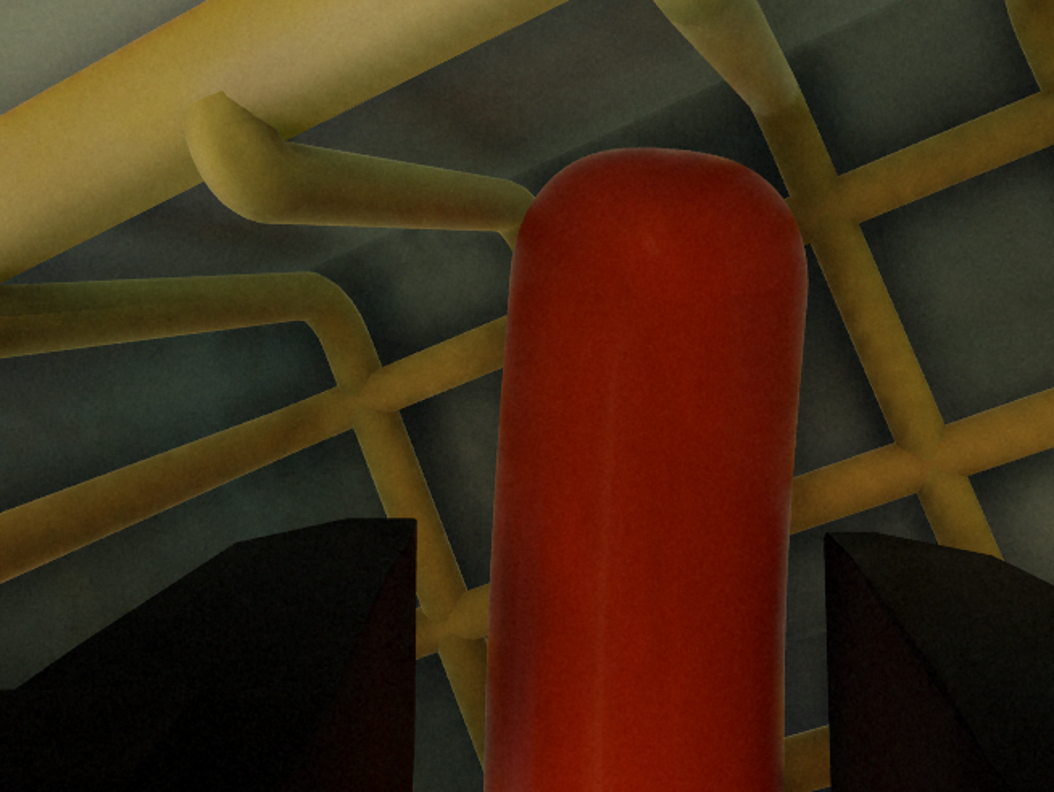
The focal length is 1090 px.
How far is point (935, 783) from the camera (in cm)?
6.1
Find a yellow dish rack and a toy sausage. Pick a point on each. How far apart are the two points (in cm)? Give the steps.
Yellow dish rack: pixel (321, 18), depth ≈ 6.1 cm
Toy sausage: pixel (703, 300), depth ≈ 8.2 cm
Offset in the image plane ≈ 3.0 cm
Depth offset = 8.2 - 6.1 = 2.1 cm
Total distance = √(offset in the image plane² + depth offset²) = √(3.0² + 2.1²) = 3.7 cm
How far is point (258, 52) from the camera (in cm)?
6.3
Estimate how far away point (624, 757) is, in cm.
8.2
